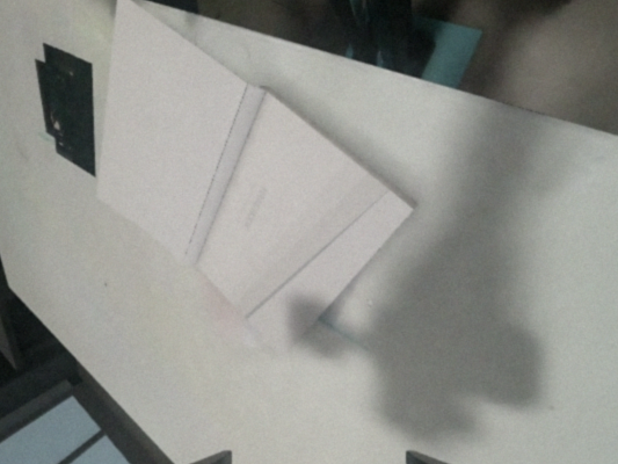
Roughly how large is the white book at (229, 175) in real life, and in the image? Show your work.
Physical size ~ 28.4 cm
Endpoints: (110, 72), (350, 280)
Apparent size = sqrt((350 - 110)**2 + (280 - 72)**2) = 318 px
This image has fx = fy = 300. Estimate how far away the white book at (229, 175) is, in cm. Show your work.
Distance = focal length * physical size / apparent size = 300 * 28.4 / 318 = 26.8 cm
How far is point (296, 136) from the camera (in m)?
0.231
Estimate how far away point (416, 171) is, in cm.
20.8
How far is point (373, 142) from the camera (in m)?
0.216
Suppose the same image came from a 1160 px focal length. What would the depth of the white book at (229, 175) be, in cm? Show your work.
Distance = focal length * physical size / apparent size = 1160 * 28.4 / 318 = 103.6 cm
